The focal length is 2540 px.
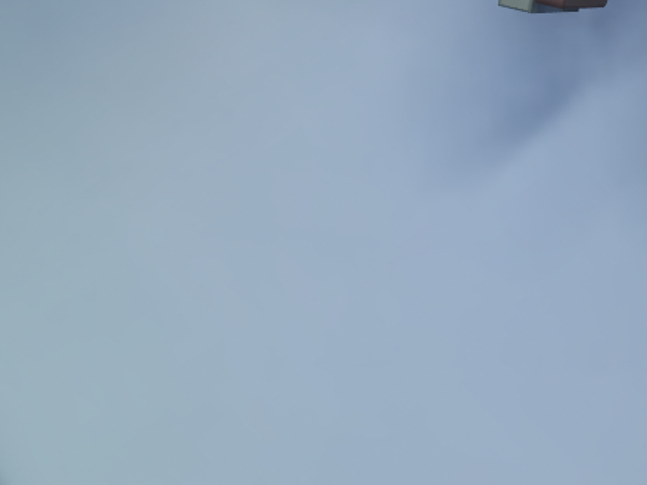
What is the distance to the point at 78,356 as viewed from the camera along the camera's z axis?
265 millimetres

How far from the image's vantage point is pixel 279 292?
267 millimetres

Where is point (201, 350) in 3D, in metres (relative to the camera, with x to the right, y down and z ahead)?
(-0.013, 0.011, 0.264)

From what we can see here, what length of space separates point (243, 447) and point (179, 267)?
0.080 feet

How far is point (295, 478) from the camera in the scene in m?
0.253

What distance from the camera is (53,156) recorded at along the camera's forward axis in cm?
28.2

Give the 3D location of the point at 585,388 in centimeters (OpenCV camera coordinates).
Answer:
(2.6, 1.5, 25.6)

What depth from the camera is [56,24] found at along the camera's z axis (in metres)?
0.294

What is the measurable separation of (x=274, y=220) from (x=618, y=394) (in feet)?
0.141

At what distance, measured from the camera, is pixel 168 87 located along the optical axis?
28.6cm

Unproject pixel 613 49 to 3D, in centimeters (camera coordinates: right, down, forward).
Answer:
(3.3, -2.2, 28.3)

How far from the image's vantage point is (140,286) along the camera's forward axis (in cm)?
27.0

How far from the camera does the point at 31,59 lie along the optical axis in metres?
0.291

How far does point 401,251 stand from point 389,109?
2.0 cm

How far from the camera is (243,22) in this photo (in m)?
0.291
